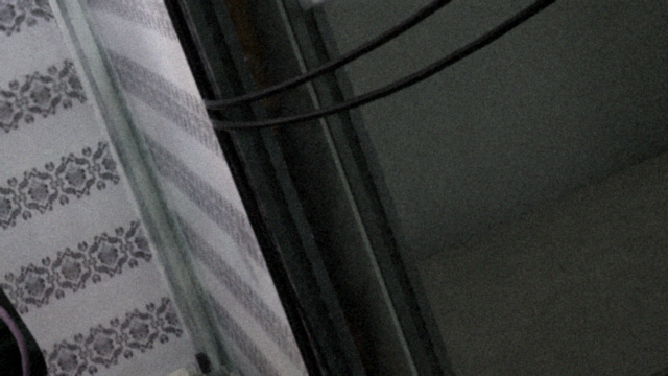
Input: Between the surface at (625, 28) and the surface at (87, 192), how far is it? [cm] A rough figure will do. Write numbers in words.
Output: Ninety-three centimetres.
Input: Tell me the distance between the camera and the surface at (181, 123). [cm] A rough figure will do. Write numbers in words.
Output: One hundred seventy-six centimetres.
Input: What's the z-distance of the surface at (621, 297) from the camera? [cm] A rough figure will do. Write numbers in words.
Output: One hundred ninety-eight centimetres.
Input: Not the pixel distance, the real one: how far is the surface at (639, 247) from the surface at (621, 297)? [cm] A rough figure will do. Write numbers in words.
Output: Seventeen centimetres.
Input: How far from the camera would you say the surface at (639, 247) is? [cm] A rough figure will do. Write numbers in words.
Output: Two hundred twelve centimetres.
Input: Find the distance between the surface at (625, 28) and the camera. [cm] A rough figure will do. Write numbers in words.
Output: Two hundred forty-seven centimetres.
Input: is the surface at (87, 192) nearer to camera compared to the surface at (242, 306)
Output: No.
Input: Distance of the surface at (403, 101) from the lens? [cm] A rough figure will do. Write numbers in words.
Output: Two hundred thirty-nine centimetres.
